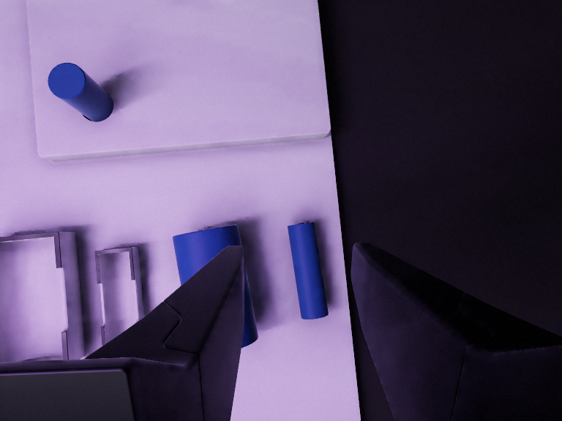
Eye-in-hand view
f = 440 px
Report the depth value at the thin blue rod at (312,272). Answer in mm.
Roughly 225 millimetres.
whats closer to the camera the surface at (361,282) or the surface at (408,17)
The surface at (361,282).
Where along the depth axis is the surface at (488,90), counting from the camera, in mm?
Roughly 257 millimetres.
